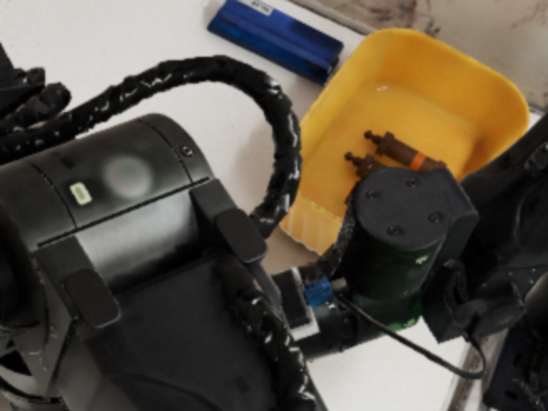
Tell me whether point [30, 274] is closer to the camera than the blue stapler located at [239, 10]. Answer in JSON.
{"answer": true}

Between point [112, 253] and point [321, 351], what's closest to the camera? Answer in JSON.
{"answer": "point [112, 253]"}

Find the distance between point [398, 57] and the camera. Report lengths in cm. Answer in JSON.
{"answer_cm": 108}

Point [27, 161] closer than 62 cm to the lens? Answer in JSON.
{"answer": true}

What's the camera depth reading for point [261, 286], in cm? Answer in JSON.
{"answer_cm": 34}

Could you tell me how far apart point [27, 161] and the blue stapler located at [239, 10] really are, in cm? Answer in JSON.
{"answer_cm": 75}

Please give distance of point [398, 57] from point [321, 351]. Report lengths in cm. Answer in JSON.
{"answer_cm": 44}

